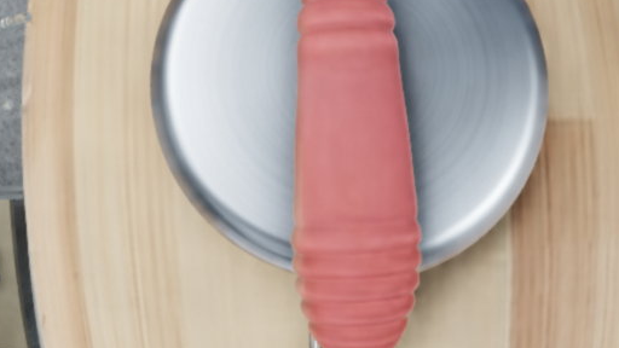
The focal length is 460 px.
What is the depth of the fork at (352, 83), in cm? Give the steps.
Physical size ≈ 1.8 cm
Edges: (297, 86), (401, 82)
Size in the image = √((401 - 297)² + (86 - 82)²) = 104 px
Distance = focal length · physical size / size in the image = 460 · 1.8 / 104 = 8.0 cm
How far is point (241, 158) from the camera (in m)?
0.091
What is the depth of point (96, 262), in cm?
12.0
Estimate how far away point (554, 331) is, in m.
0.121
